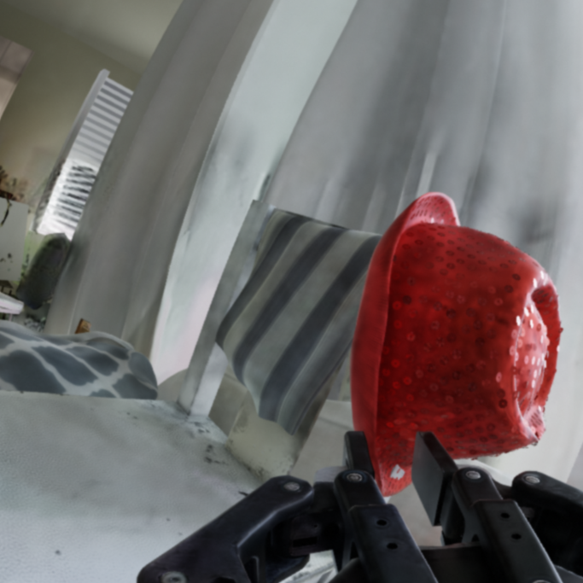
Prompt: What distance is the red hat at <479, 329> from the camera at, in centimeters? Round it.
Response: Depth: 19 centimeters.

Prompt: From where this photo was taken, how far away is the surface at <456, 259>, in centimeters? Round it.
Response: About 22 centimeters from the camera.

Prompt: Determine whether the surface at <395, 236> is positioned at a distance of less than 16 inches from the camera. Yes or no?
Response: yes

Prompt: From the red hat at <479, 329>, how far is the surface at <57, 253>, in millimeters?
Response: About 1807 millimeters, straight-line.

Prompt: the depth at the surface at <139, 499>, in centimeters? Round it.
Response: Looks like 27 centimeters.

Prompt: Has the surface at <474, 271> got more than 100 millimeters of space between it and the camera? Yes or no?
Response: yes

